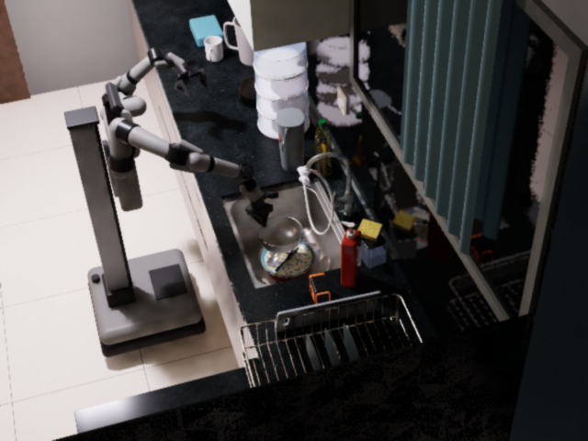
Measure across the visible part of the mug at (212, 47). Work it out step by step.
Real size ≈ 12.9 cm
Edges: (212, 36), (214, 61)
Size in pixels = √((214 - 212)² + (61 - 36)²) = 25 px
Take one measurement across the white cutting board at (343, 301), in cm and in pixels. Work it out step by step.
Real size ≈ 36.5 cm
Edges: (277, 315), (381, 293)
Size in pixels = √((381 - 277)² + (315 - 293)²) = 106 px
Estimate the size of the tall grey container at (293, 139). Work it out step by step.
Real size ≈ 27.5 cm
Edges: (290, 107), (290, 171)
Size in pixels = 171 - 107 = 64 px
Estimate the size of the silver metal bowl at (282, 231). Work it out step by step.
Real size ≈ 17.8 cm
Edges: (258, 234), (302, 234)
Size in pixels = 302 - 258 = 44 px
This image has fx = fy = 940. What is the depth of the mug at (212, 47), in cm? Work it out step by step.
Distance from the camera = focal length × real size / size in pixels = 940 × 12.9 / 25 = 485.0 cm
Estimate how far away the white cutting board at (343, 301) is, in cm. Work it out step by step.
Distance from the camera = focal length × real size / size in pixels = 940 × 36.5 / 106 = 323.7 cm
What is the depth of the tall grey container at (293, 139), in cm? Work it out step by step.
Distance from the camera = focal length × real size / size in pixels = 940 × 27.5 / 64 = 403.9 cm
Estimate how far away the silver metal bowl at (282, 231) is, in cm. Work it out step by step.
Distance from the camera = focal length × real size / size in pixels = 940 × 17.8 / 44 = 380.3 cm
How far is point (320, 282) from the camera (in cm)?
339.0
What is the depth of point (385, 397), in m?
2.482
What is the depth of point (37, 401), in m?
4.216
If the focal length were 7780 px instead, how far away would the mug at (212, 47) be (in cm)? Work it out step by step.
Distance from the camera = focal length × real size / size in pixels = 7780 × 12.9 / 25 = 4014.5 cm
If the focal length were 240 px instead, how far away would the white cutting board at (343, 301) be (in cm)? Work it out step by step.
Distance from the camera = focal length × real size / size in pixels = 240 × 36.5 / 106 = 82.6 cm
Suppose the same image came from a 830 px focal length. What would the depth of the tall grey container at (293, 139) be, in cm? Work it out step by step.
Distance from the camera = focal length × real size / size in pixels = 830 × 27.5 / 64 = 356.6 cm
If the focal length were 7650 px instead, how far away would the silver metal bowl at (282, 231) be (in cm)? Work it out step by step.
Distance from the camera = focal length × real size / size in pixels = 7650 × 17.8 / 44 = 3094.8 cm
